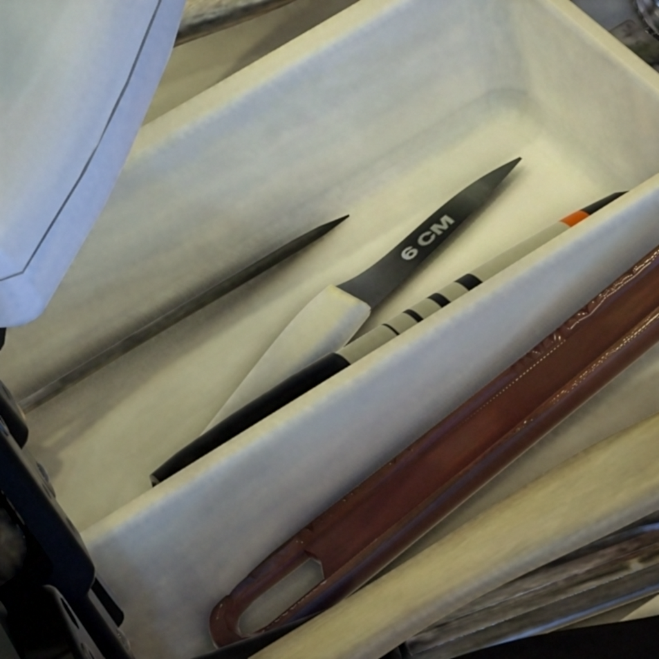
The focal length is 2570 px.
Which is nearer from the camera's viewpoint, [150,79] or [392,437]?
[150,79]

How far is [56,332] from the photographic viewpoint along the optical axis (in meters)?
0.626

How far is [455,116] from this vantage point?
658mm

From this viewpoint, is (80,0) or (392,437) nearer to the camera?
(80,0)

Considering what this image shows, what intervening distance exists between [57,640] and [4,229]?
10.7 centimetres

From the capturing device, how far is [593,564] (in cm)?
55.6

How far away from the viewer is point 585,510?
20.33 inches

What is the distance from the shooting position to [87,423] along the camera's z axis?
0.619m

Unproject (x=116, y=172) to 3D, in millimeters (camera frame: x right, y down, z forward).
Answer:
(-27, -20, 325)

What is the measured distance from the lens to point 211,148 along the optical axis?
623 mm

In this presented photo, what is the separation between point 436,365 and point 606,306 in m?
0.040

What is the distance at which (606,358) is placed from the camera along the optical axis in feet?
1.820

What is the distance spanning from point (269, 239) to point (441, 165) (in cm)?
4.8

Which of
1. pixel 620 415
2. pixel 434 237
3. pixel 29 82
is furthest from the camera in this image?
pixel 434 237

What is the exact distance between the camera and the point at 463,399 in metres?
0.575

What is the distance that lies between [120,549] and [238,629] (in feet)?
0.125

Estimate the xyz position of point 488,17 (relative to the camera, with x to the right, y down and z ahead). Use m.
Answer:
(0.040, -0.079, 0.645)
